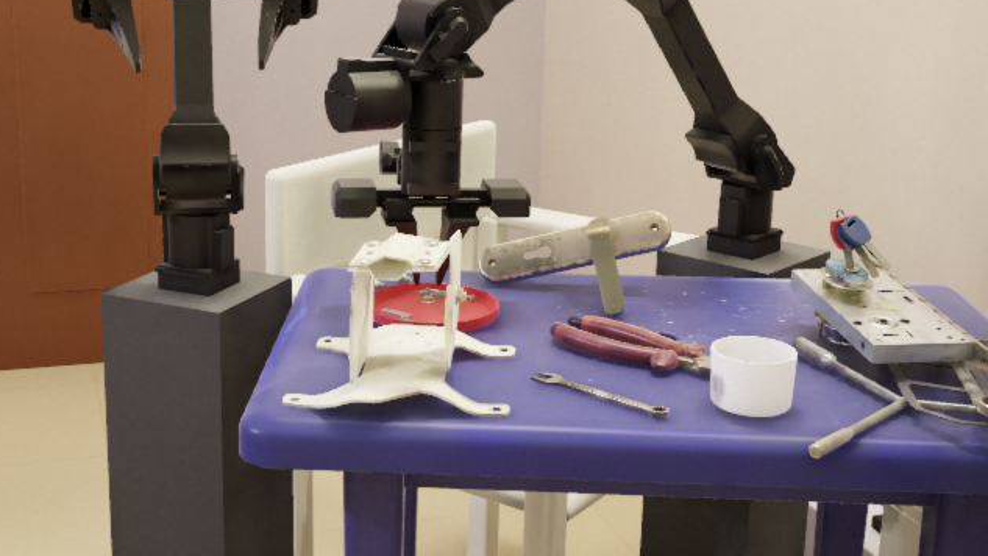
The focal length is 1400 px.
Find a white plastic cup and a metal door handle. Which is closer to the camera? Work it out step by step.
White plastic cup: at (748, 389), depth ≈ 108.5 cm
Metal door handle: at (626, 230), depth ≈ 141.2 cm
Compare the depths: 108.5 < 141.2
Closer to the camera: white plastic cup
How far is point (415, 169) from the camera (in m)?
1.315
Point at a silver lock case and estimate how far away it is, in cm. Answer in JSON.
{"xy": [854, 308], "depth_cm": 122.1}
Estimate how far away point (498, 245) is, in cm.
144.2
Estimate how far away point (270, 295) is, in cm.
143.2
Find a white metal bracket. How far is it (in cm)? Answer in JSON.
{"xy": [411, 366], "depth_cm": 114.4}
